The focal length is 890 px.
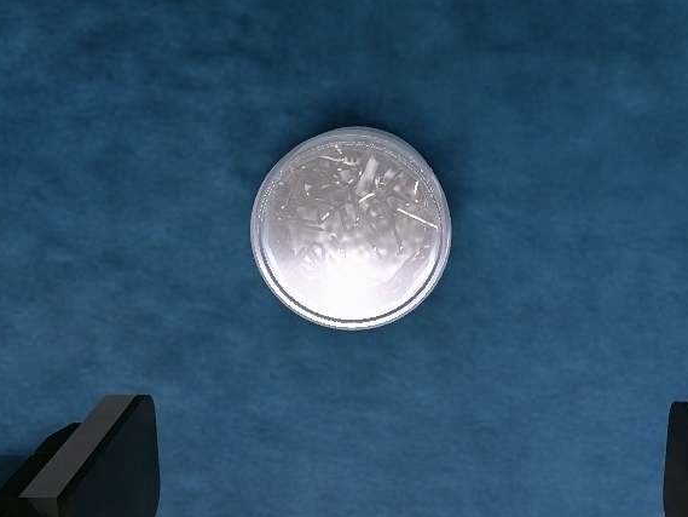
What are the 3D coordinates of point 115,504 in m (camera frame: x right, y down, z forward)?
(-0.033, 0.036, 0.132)

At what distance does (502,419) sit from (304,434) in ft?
0.225

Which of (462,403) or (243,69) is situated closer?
(243,69)

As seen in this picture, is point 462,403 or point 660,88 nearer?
point 660,88

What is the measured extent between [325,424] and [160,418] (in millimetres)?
58

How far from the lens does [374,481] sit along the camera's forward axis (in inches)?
12.33

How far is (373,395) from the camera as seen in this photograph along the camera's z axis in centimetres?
30.6

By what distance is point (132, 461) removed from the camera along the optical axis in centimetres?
14.0

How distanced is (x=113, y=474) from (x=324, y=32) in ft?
0.591

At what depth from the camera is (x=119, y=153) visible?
292 mm

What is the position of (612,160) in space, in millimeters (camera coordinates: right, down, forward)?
(85, -31, 281)

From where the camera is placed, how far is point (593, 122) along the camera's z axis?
27.8 cm

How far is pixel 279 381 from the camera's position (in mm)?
307

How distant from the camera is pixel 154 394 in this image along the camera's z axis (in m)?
0.311

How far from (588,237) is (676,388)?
2.39 inches

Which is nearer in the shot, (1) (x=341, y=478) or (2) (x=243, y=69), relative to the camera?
(2) (x=243, y=69)

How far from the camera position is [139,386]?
311 millimetres

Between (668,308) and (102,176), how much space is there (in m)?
0.190

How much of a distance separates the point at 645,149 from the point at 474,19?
67 mm

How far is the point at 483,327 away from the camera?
0.297 meters

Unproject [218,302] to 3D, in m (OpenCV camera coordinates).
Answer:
(-0.042, 0.015, 0.302)
